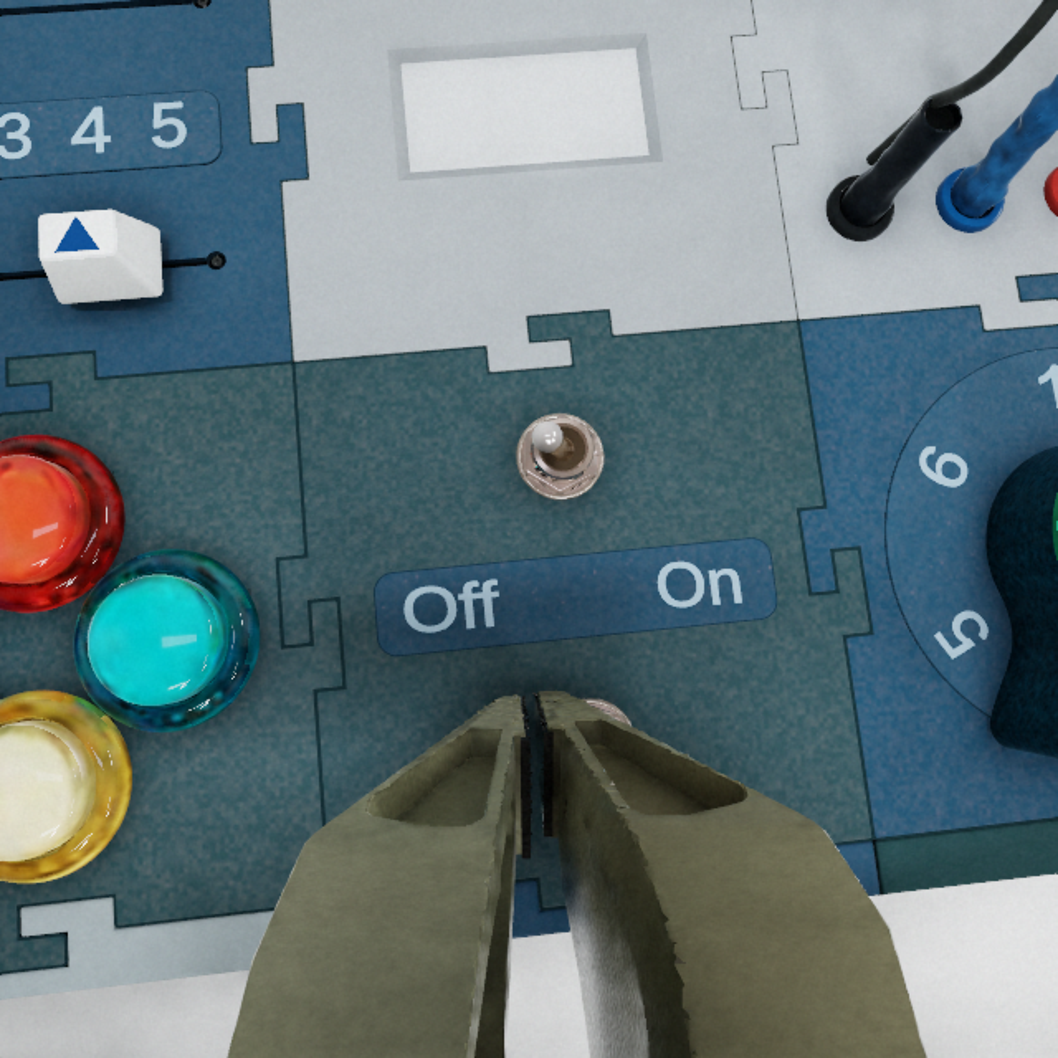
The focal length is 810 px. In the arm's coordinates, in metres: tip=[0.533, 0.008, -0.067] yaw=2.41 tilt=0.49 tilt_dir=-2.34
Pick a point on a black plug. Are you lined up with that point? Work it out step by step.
Black plug: at (878, 197)
Going straight down, the gripper lands at: (529, 722)
Error right in the picture ≈ 0.068 m
Error up in the picture ≈ 0.098 m
Picture right, in the arm's axes = (cos(yaw), sin(yaw)) = (cos(2.41), sin(2.41)) = (-0.744, 0.668)
Picture up, in the arm's axes = (-sin(yaw), cos(yaw)) = (-0.668, -0.744)
Move = error right * picture right + error up * picture up = 0.068 * (-0.744, 0.668) + 0.098 * (-0.668, -0.744) = (-0.116, -0.027) m
Goal = tip + move = (0.533, 0.008) + (-0.116, -0.027) = (0.417, -0.019) m
Distance to move = sqrt((-0.116)^2 + (-0.027)^2) = 0.119 m
Lined up (within 0.02 m)? 0.119 >= 0.02, so no
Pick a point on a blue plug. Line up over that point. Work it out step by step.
Blue plug: at (964, 194)
Going straight down, the gripper lands at: (529, 722)
Error right in the picture ≈ 0.088 m
Error up in the picture ≈ 0.101 m
Picture right, in the arm's axes = (cos(yaw), sin(yaw)) = (cos(2.41), sin(2.41)) = (-0.744, 0.668)
Picture up, in the arm's axes = (-sin(yaw), cos(yaw)) = (-0.668, -0.744)
Move = error right * picture right + error up * picture up = 0.088 * (-0.744, 0.668) + 0.101 * (-0.668, -0.744) = (-0.133, -0.016) m
Goal = tip + move = (0.533, 0.008) + (-0.133, -0.016) = (0.400, -0.008) m
Distance to move = sqrt((-0.133)^2 + (-0.016)^2) = 0.134 m
Lined up to begin with (within 0.02 m)? 0.134 >= 0.02, so no
